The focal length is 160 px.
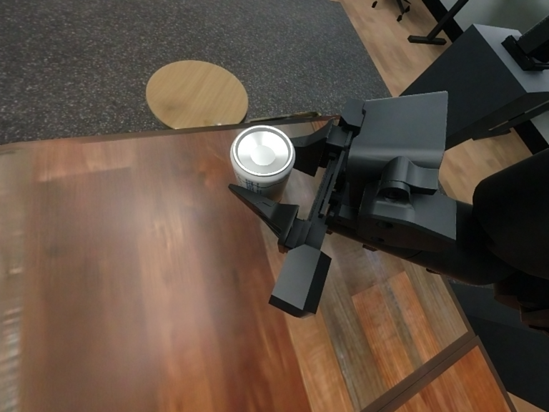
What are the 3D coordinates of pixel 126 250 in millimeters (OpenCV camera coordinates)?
(-180, 54, 193)

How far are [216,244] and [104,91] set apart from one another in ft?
4.66

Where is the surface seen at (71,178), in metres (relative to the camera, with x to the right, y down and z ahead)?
(-0.257, -0.035, 0.202)

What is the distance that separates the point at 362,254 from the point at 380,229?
8.80 inches

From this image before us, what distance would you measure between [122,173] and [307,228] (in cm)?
25.6

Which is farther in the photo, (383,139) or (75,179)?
(75,179)

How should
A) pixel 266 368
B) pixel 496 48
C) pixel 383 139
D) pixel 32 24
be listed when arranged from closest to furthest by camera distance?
pixel 383 139 < pixel 266 368 < pixel 496 48 < pixel 32 24

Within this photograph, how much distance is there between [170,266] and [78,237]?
0.356ft

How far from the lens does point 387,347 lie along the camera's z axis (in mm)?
226

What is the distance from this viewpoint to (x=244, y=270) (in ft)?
0.70

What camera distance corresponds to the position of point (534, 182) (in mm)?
65

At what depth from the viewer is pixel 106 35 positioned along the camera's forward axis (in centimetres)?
107.5

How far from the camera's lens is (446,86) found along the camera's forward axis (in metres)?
0.30

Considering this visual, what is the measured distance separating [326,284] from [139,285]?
0.24 m

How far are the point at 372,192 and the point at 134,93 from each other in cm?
148.7

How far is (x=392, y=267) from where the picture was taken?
0.862 ft

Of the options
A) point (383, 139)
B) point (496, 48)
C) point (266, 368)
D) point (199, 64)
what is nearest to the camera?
point (383, 139)

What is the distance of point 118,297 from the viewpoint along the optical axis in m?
0.18

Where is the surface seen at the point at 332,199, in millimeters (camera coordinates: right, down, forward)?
(50, -6, 137)

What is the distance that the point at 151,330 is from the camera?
0.584 feet

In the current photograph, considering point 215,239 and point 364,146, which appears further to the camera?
point 215,239

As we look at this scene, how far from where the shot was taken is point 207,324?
0.19 meters

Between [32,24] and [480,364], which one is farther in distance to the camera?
[32,24]
